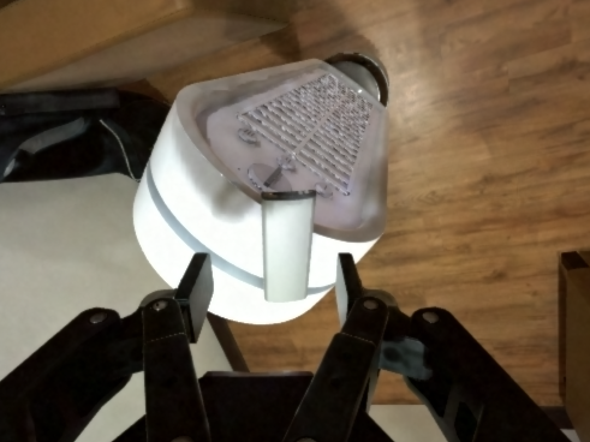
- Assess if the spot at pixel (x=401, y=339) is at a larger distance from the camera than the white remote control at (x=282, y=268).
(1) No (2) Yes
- 1
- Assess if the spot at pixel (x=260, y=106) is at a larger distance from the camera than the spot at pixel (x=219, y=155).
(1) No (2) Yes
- 2
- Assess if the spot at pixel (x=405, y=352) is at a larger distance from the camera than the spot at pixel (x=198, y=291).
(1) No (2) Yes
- 1
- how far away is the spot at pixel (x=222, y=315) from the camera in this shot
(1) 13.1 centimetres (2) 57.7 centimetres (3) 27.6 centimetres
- 3
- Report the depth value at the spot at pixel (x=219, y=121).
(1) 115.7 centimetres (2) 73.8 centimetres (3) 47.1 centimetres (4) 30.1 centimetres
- 4
